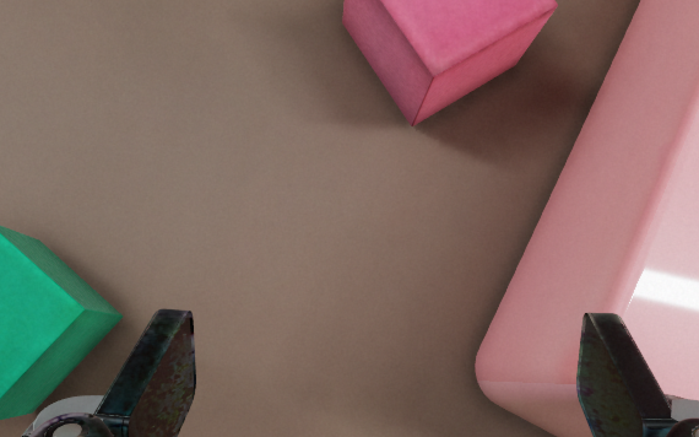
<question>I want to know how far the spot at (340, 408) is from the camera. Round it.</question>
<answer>29cm.</answer>
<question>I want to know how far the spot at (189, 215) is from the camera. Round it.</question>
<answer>30cm.</answer>
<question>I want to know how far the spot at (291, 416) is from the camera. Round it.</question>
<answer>29cm.</answer>
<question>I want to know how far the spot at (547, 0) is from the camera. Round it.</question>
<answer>27cm.</answer>
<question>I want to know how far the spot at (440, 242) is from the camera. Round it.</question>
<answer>31cm.</answer>
